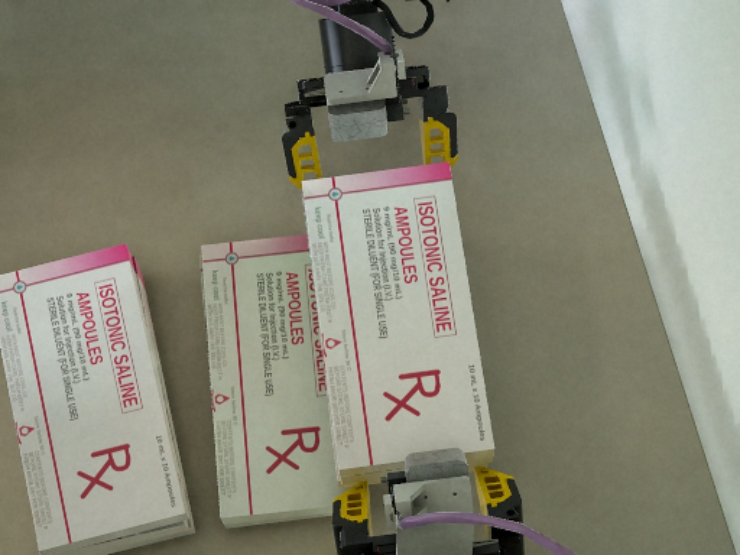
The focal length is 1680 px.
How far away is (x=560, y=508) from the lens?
4.331 ft

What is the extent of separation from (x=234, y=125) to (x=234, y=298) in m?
0.178

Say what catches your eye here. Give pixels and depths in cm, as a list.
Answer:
- medicine box [64,437]: 128.1 cm

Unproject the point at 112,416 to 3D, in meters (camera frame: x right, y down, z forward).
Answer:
(-0.197, 0.107, 1.285)

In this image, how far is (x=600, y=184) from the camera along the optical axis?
1408 mm

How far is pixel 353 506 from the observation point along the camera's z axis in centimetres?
121.7

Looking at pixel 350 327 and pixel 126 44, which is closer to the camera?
pixel 350 327

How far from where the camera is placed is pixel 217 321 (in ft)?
4.369

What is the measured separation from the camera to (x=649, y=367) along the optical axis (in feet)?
4.444

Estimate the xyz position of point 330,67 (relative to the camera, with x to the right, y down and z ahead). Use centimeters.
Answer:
(-3.1, -16.2, 129.3)

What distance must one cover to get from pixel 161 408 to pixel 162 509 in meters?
0.078

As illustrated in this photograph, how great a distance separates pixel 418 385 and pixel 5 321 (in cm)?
33.8

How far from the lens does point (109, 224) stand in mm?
1412

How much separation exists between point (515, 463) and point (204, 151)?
0.374m

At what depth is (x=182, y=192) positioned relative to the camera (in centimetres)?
141.9

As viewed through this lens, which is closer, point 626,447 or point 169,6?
point 626,447

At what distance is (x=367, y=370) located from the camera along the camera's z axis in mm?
1216

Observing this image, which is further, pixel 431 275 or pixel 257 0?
pixel 257 0
